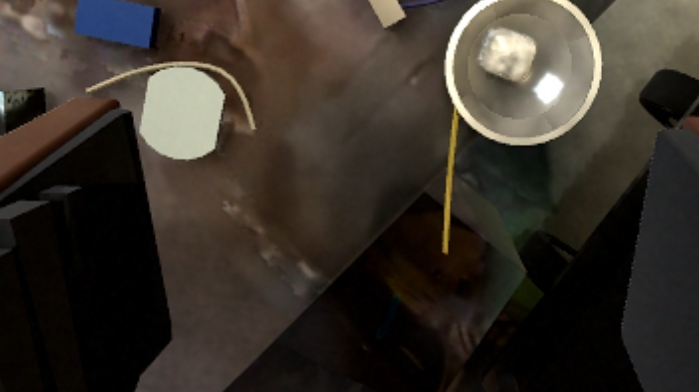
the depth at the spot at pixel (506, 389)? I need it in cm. I'd estimate 57.7 centimeters.
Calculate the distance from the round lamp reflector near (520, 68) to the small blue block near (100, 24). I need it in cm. roughly 10.3 centimeters
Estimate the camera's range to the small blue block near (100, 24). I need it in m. Depth: 0.161 meters.
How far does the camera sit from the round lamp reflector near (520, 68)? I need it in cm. Close to 14.8 centimeters.
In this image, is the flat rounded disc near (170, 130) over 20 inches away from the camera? No.
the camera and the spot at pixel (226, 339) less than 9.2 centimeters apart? No.
